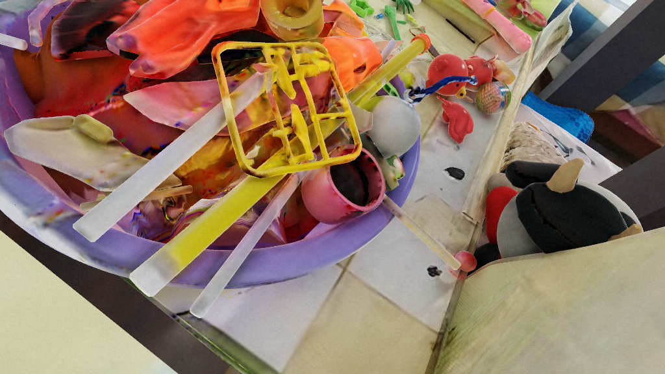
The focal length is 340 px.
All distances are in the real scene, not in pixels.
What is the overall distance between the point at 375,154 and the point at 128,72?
0.19 m

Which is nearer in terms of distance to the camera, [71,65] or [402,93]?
[71,65]

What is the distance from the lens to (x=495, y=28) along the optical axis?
0.66 m

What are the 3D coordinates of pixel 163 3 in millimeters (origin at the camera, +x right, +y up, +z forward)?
(-113, 123, 227)

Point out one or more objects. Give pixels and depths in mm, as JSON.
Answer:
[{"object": "yellow sprue", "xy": [282, 77], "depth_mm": 228}, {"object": "long whitish strip", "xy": [115, 210], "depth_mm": 173}, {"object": "red toy", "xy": [464, 121], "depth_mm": 494}, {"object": "long yellow stick", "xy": [174, 261], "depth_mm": 168}, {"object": "beige pointed toy", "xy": [95, 165], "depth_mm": 208}]

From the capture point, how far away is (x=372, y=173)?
0.26 m

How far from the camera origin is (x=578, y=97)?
1174 millimetres

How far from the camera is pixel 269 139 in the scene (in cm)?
22.0

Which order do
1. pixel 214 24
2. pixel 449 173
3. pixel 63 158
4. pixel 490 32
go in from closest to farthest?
1. pixel 63 158
2. pixel 214 24
3. pixel 449 173
4. pixel 490 32

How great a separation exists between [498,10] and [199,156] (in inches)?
29.53

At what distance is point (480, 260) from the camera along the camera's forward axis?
424 mm

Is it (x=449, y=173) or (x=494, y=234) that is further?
(x=449, y=173)

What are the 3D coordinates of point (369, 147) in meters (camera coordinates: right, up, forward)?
(0.028, 0.030, 0.255)

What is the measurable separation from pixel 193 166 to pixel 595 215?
0.32 metres

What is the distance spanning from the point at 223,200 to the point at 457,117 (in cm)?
40.0

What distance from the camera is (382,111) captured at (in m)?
0.28

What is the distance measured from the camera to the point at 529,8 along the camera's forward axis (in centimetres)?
68.7

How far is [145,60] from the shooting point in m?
0.20
